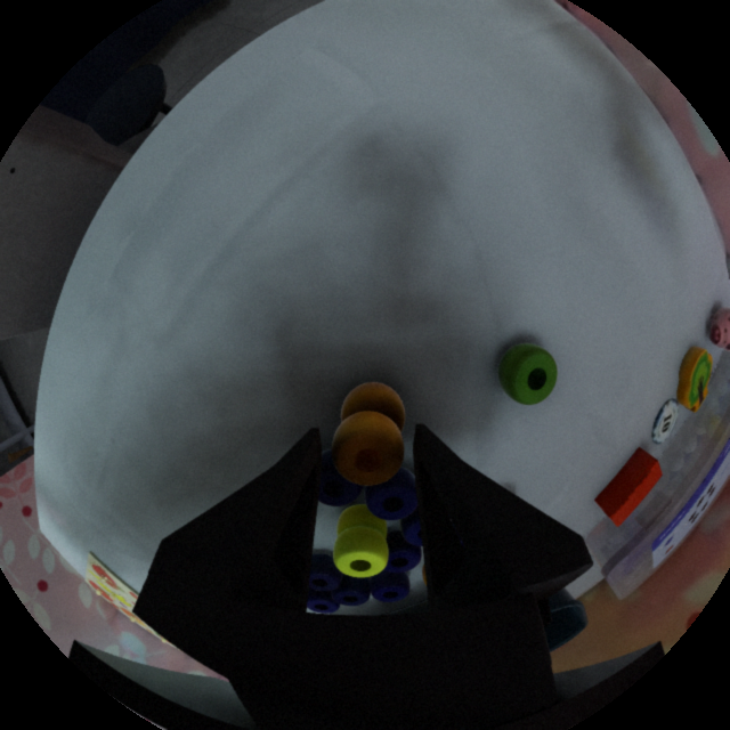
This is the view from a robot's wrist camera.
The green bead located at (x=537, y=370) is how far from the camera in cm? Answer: Approx. 12.0 cm.
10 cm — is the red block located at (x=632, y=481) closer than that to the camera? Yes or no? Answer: No.
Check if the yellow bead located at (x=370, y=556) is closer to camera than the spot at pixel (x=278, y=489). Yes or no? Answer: No.
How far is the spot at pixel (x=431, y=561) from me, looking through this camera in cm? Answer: Approx. 7.7 cm.
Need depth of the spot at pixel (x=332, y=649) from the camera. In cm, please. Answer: Approx. 2.7 cm.
